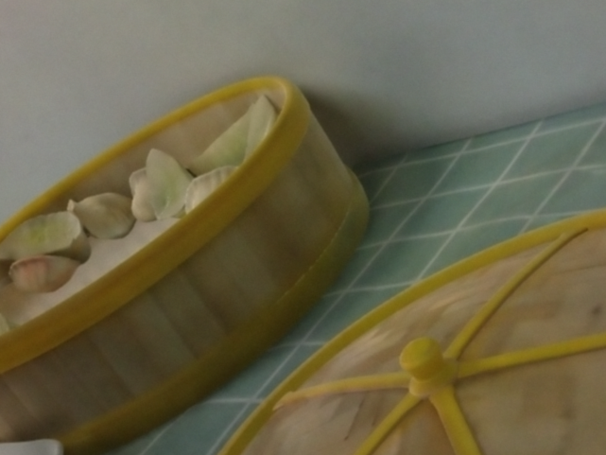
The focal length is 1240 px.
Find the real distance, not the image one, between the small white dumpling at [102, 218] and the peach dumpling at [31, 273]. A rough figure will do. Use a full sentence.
Going straight from the small white dumpling at [102, 218] to the peach dumpling at [31, 273] covers 6 centimeters.
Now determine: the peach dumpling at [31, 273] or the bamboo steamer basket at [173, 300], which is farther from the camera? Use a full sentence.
When the peach dumpling at [31, 273] and the bamboo steamer basket at [173, 300] are compared by camera distance, the farther is the peach dumpling.
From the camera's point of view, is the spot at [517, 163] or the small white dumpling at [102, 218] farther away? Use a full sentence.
Of the small white dumpling at [102, 218] and the spot at [517, 163], the more remote from the camera is the small white dumpling at [102, 218].
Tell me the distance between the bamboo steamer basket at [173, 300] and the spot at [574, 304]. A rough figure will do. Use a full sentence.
A string stretched from the bamboo steamer basket at [173, 300] to the spot at [574, 304] would measure 22 centimeters.
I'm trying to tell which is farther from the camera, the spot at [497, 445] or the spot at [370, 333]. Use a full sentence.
Of the spot at [497, 445] and the spot at [370, 333], the one sitting further away is the spot at [370, 333].
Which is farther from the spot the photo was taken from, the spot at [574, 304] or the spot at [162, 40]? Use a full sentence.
Depth comparison of the spot at [574, 304] and the spot at [162, 40]: the farther is the spot at [162, 40].
